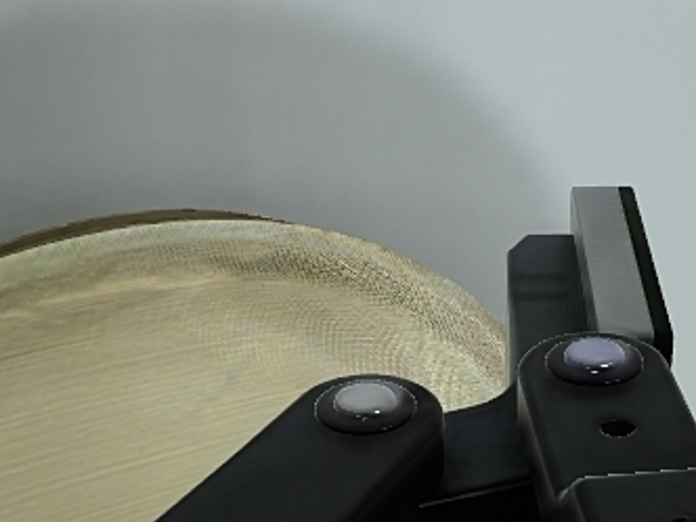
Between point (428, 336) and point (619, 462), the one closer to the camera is point (619, 462).
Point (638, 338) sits 12.8 centimeters from the camera.
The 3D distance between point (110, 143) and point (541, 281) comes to 16.1 centimeters.
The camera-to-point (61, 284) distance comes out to 25.8 centimeters.
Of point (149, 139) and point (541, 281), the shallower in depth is point (541, 281).
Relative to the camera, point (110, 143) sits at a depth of 29.3 centimeters.
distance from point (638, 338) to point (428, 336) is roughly 18.6 centimeters
